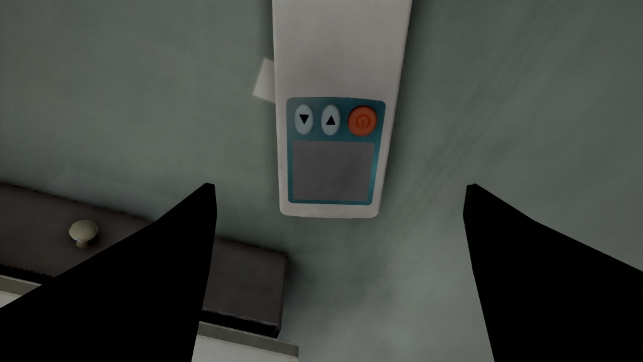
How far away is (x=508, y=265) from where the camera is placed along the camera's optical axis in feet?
0.301

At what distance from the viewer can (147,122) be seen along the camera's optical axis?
0.197 metres

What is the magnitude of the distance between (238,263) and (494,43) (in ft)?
0.624

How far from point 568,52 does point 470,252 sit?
12.9 cm

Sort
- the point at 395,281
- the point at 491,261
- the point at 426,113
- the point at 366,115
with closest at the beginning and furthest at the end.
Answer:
the point at 491,261, the point at 366,115, the point at 426,113, the point at 395,281

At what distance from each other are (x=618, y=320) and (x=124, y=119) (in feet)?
0.706

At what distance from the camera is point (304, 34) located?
151 millimetres

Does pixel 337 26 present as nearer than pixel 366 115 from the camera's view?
Yes

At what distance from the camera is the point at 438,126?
198 mm

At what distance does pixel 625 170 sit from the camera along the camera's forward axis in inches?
8.42

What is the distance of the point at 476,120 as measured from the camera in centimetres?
19.6

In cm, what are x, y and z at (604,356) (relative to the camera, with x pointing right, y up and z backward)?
(4.9, -3.1, -6.3)

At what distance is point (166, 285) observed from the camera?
8.4cm

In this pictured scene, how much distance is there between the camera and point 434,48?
175mm

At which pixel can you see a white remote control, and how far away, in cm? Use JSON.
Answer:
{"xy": [351, 86], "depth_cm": 16.4}

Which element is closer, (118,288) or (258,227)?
(118,288)

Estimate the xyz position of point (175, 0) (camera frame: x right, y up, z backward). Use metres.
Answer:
(-0.066, 0.082, -0.163)

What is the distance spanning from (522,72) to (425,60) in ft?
0.165
